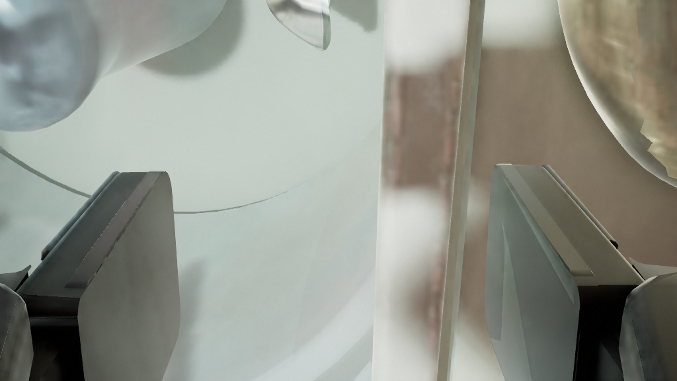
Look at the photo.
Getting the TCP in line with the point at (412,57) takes 1.5 cm to the right and 1.5 cm up.
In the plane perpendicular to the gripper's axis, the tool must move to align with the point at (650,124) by 5.5 cm to the right and 0.6 cm up.
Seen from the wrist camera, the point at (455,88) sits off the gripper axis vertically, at 0.8 cm up.
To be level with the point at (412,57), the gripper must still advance 6.1 cm.
